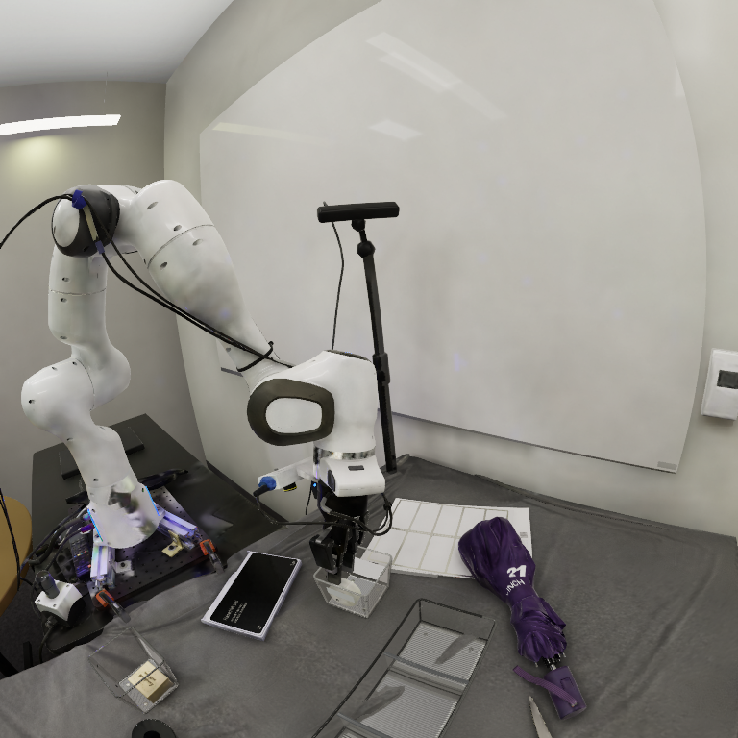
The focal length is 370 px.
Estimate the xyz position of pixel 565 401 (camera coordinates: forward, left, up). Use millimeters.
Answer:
(696, -409, -67)

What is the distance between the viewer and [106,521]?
572 millimetres

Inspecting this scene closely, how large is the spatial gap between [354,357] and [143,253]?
313 mm

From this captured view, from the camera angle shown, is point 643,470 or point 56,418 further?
point 643,470

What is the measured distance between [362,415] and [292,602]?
377 mm

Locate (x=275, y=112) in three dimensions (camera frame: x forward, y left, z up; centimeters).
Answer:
(105.5, 32.8, 89.7)

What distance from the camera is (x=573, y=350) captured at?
66.1 centimetres

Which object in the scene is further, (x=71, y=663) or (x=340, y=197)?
(x=340, y=197)

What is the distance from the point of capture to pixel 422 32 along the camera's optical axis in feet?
2.103

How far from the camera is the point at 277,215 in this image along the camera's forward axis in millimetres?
1172

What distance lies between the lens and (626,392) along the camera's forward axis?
0.601 metres

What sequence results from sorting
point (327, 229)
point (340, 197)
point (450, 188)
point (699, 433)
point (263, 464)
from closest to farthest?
1. point (699, 433)
2. point (450, 188)
3. point (340, 197)
4. point (327, 229)
5. point (263, 464)

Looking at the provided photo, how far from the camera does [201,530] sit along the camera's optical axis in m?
0.724

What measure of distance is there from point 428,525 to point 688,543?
1.896 ft

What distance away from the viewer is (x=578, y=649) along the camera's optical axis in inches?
14.83

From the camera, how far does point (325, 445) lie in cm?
48.3

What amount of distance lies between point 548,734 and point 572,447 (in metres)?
0.572
